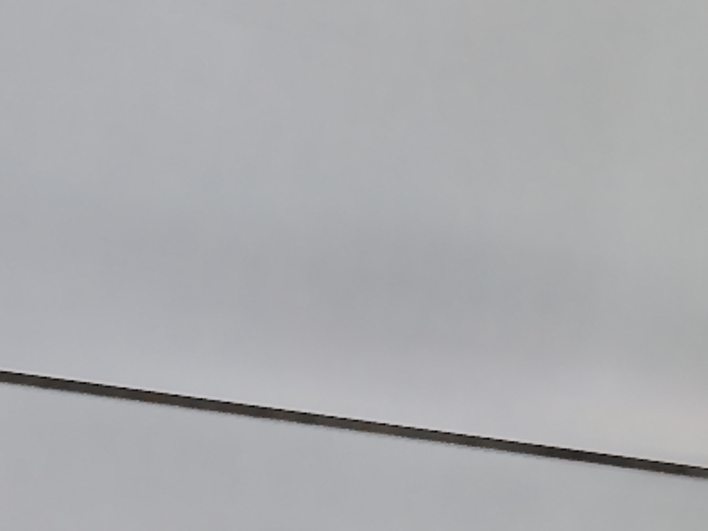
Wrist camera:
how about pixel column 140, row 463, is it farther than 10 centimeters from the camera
Yep

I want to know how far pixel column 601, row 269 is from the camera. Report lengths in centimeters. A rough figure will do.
The depth is 31 centimeters.

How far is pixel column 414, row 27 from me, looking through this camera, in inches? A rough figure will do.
About 12 inches.

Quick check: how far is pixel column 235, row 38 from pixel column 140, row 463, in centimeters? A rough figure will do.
roughly 8 centimeters

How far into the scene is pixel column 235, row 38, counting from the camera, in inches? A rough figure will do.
Depth: 11 inches.

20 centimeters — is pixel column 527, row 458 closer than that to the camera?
Nope

